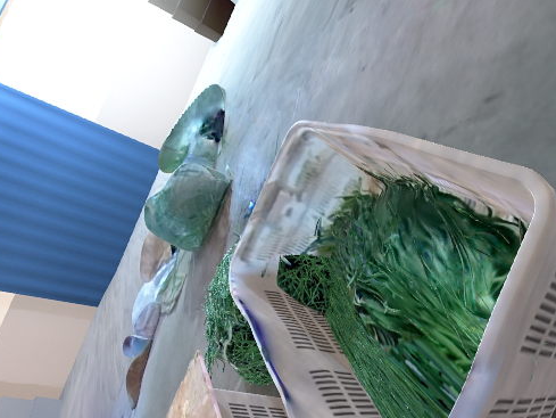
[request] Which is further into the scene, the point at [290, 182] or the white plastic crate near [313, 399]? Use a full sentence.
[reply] Of the two, the point at [290, 182] and the white plastic crate near [313, 399], the farther is the point at [290, 182].
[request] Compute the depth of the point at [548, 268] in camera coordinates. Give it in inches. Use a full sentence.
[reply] From the lens, the point at [548, 268] is about 13.5 inches away.
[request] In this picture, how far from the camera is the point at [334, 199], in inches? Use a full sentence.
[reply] The depth at the point at [334, 199] is 37.8 inches.
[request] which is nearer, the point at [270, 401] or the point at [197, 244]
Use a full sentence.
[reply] Of the point at [270, 401] and the point at [197, 244], the one in front from the camera's view is the point at [270, 401].
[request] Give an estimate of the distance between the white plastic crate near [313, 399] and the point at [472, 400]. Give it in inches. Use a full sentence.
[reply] In the real scene, the white plastic crate near [313, 399] and the point at [472, 400] are separated by 13.4 inches, point to point.
